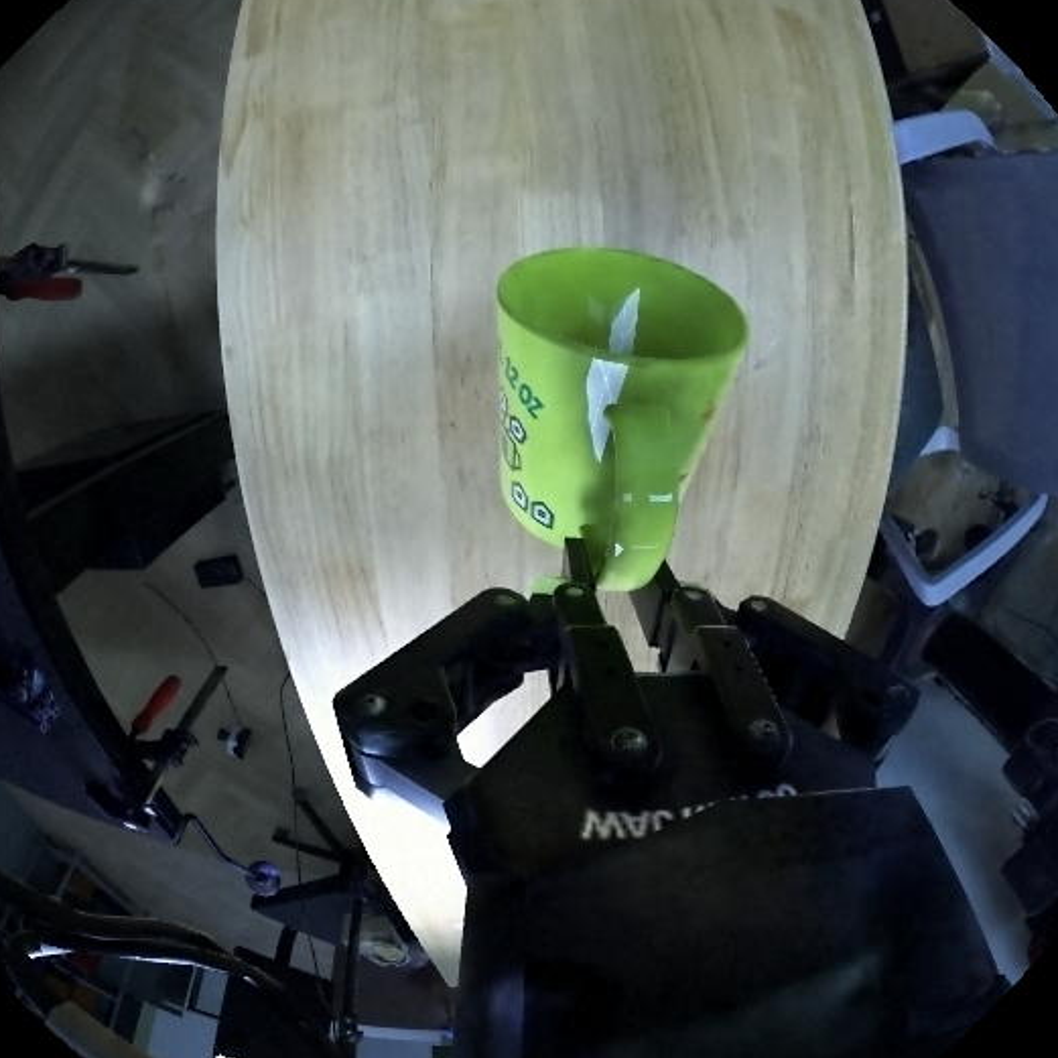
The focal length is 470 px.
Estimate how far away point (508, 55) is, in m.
0.188
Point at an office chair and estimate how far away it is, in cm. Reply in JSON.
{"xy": [1004, 407], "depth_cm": 40.4}
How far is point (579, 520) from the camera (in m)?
0.175
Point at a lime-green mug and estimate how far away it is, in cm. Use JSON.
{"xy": [573, 388], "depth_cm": 12.9}
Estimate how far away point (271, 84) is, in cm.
17.8
